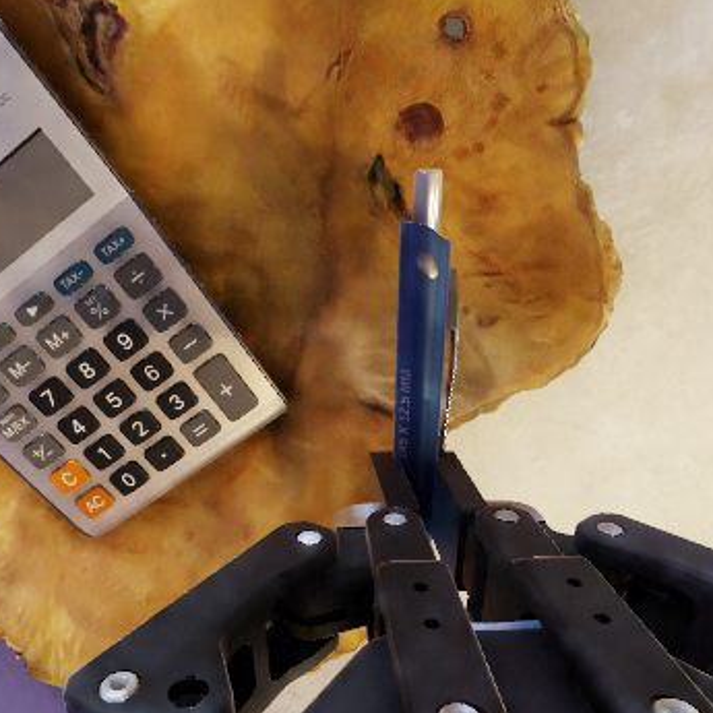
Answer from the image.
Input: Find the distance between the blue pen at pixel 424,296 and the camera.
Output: 145 mm.
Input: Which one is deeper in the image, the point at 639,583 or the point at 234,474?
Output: The point at 234,474.
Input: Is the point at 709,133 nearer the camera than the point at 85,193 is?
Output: No.
